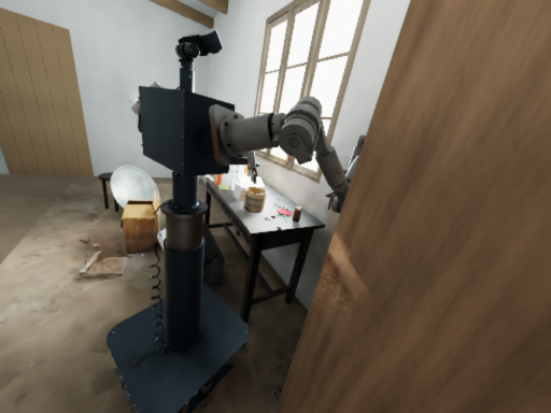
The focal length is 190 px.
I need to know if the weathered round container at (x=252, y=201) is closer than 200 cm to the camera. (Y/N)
Y

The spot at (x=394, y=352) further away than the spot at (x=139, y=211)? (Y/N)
N

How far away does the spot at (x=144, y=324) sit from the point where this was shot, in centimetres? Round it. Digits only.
99

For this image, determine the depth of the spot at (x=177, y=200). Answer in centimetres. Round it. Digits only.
68

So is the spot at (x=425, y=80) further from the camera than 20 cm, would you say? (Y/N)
Y

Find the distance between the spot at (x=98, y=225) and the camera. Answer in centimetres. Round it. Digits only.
208

